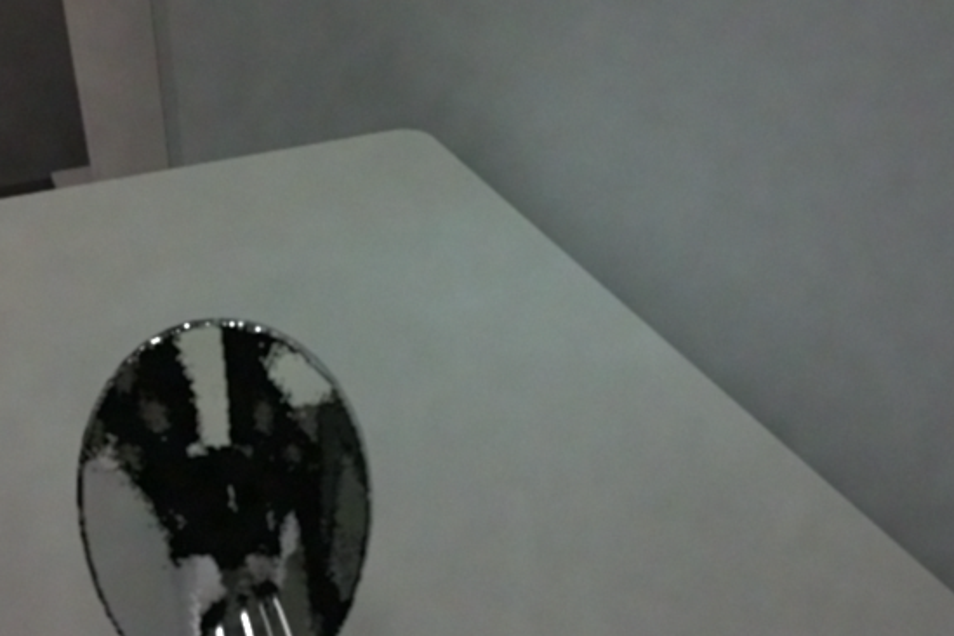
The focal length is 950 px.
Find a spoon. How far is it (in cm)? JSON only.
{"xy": [266, 515], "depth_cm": 9.4}
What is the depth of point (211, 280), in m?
0.544
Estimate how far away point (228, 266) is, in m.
0.556
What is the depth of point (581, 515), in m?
0.402
